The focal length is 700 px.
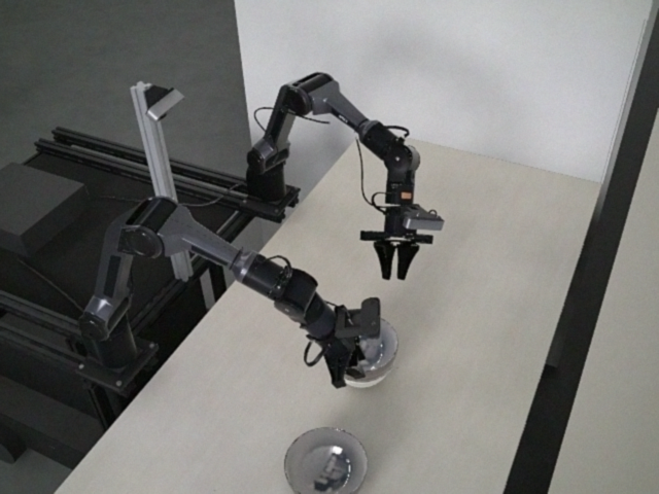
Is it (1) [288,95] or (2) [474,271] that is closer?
(1) [288,95]

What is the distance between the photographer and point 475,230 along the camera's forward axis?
1.739m

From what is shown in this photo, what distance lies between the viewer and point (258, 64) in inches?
84.92

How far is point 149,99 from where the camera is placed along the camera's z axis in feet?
4.340

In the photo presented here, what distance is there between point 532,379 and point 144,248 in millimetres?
790

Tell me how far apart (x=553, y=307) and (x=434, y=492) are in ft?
1.748

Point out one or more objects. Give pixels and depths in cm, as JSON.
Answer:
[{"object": "grey bowl", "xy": [337, 471], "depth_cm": 123.5}]

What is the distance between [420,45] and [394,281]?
673 millimetres

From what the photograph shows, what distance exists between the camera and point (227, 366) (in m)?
1.436

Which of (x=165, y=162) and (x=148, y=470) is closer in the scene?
(x=148, y=470)

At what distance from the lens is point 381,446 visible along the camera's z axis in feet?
4.212

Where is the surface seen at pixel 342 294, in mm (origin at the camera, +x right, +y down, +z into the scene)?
(29, 108, 1582)

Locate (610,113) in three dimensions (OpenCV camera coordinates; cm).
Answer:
(69.6, -33.1, 174.3)

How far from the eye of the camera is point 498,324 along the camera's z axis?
1.500m

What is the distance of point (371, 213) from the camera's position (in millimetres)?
1802

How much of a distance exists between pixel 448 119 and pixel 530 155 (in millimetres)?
246

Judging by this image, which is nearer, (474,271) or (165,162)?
(165,162)

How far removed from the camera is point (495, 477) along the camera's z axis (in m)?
1.230
